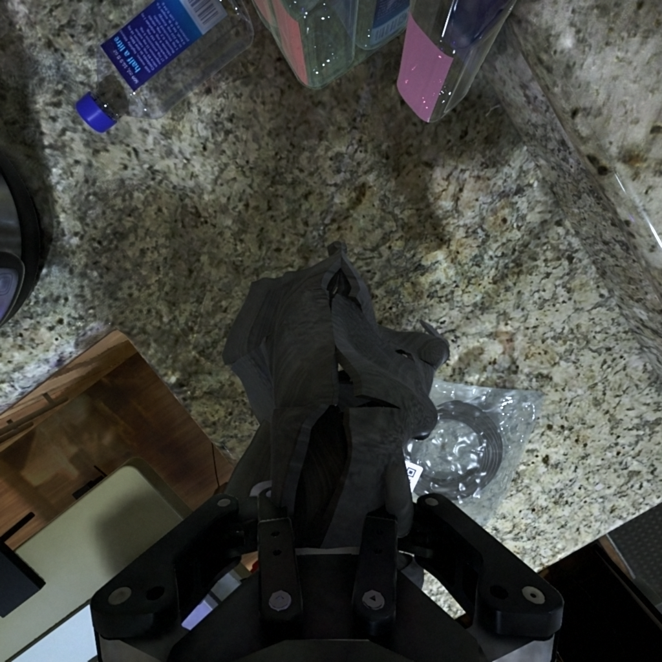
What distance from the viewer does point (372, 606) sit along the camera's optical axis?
103 millimetres

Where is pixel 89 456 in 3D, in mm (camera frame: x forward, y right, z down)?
(1402, -875, 454)

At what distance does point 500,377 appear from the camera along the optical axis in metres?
0.447

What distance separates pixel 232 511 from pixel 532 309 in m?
0.397

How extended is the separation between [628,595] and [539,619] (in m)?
1.839

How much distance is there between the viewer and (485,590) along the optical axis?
0.370 ft

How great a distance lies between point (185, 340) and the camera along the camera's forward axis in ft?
1.454

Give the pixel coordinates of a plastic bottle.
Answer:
(434, 57)

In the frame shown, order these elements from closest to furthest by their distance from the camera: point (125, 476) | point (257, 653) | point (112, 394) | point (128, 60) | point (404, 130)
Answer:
point (257, 653) < point (128, 60) < point (404, 130) < point (125, 476) < point (112, 394)

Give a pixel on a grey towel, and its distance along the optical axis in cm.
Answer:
[351, 427], 15.0 cm

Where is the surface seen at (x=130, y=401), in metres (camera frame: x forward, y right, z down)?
(1.362, -0.707, 0.249)

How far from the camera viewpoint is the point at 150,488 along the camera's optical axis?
481 millimetres

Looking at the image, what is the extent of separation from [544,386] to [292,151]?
0.386 m

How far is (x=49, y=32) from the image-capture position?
1.269 ft

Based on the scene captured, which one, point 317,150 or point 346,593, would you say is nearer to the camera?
point 346,593

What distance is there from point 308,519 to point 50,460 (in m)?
1.644

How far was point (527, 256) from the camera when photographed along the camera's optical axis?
422mm

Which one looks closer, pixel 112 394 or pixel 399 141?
pixel 399 141

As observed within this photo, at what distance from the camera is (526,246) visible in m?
0.420
